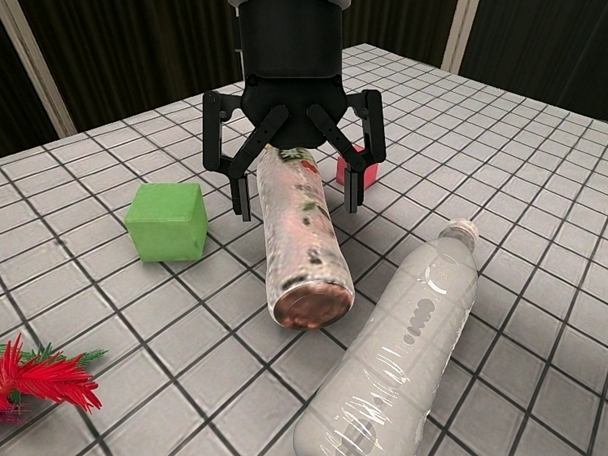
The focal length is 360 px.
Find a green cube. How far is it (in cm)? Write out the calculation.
Location: (161, 231)
Opposite edges: (124, 223), (208, 221)
Size in the image = √((208 − 124)² + (223 − 221)²) = 84 px
Actual size ≈ 7.3 cm
Depth = focal length × actual size / size in the image = 360 × 7.3 / 84 = 31.3 cm
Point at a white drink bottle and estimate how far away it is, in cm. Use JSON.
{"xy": [314, 272], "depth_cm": 23.8}
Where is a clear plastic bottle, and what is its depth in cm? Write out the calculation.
Location: (413, 306)
Opposite edges: (361, 330), (440, 381)
Size in the image = √((440 − 361)² + (381 − 330)²) = 94 px
Actual size ≈ 5.4 cm
Depth = focal length × actual size / size in the image = 360 × 5.4 / 94 = 20.7 cm
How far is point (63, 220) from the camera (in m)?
0.34
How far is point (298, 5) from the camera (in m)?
0.23
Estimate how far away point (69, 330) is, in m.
0.26
